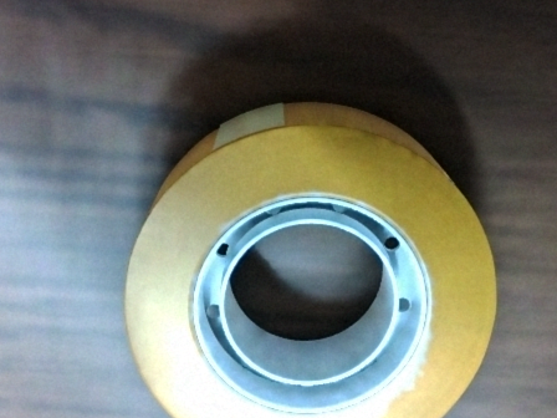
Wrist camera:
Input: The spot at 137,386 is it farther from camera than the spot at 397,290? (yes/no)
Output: Yes.
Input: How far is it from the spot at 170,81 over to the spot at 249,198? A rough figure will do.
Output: They're about 1 inch apart.
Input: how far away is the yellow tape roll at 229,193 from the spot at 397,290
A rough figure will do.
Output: I'd say 1 inch.
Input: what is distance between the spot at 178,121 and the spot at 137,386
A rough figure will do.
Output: Estimated: 2 inches.
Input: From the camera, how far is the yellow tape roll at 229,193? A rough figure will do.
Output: Around 4 inches.
